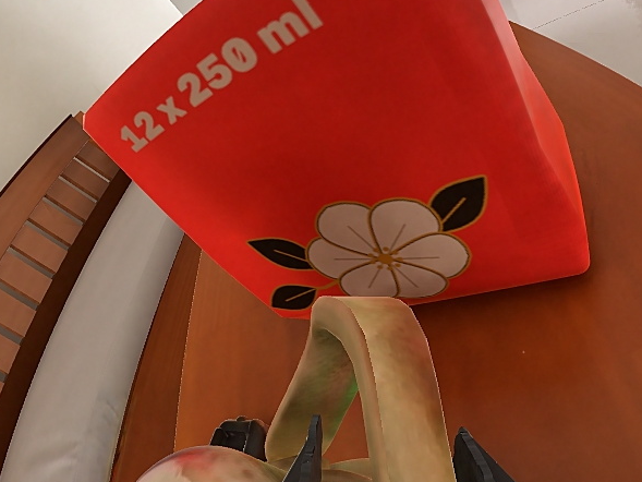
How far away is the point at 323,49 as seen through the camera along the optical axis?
6.94 inches

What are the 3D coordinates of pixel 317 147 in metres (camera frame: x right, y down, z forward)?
(-0.002, -0.047, 0.215)

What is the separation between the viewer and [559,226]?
0.213 m

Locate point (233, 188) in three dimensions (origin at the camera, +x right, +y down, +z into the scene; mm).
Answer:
(-51, -31, 248)

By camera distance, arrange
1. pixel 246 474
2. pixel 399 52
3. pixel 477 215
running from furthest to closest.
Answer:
1. pixel 477 215
2. pixel 399 52
3. pixel 246 474

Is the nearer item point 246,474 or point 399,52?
point 246,474

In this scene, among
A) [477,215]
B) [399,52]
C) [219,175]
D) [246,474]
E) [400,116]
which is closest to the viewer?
[246,474]

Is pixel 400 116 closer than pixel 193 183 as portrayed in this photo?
Yes

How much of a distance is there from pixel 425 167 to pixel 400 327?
6.10 inches

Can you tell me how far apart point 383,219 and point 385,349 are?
0.592 feet

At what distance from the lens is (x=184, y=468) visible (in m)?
0.085

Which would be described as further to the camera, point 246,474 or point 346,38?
point 346,38

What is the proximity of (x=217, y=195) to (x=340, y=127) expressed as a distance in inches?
3.66

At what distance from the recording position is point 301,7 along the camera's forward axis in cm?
16.3

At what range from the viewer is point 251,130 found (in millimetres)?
216

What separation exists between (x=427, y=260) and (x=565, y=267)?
88 mm

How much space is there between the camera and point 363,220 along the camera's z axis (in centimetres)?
24.3

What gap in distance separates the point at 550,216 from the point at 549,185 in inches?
0.81

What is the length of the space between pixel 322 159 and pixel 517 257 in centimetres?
12.8

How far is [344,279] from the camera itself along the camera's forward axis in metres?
0.287

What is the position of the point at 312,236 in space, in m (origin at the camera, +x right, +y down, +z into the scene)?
(-0.005, -0.003, 0.264)

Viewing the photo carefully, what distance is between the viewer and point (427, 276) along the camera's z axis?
0.265 metres

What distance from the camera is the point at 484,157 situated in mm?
196
